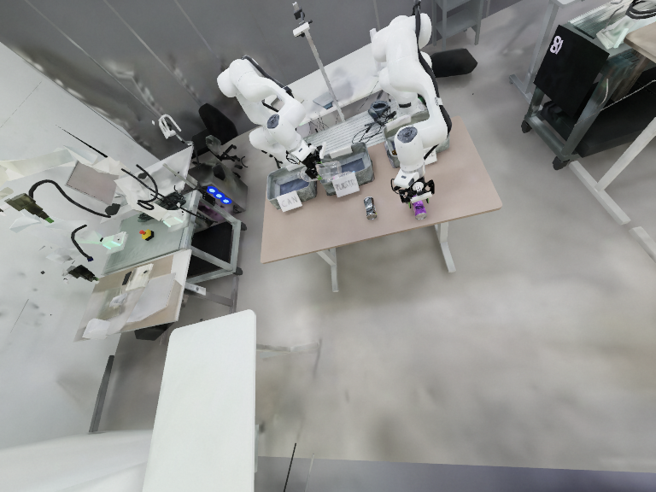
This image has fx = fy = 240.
Along the viewing direction, how far away is the point at 576,279? A rough figure will do. Don't use digits. one hundred fifty-one centimetres
Tell me how much more distant the white paper @ 290,200 is than the large clear plastic bottle @ 325,168. A rough figure will do. Don't use digits. twenty-two centimetres
what is distance of the point at 497,469 to the camera
A rough figure will do. Don't use digits. one hundred thirty centimetres
Quick one: depth of the point at 296,205? A rough figure will do. Don't use digits. one hundred forty centimetres
Find the real distance, not the image one, between the point at 576,87 and the large clear plastic bottle @ 325,168. A rough figure will do. Don't use digits. one hundred fifty-seven centimetres
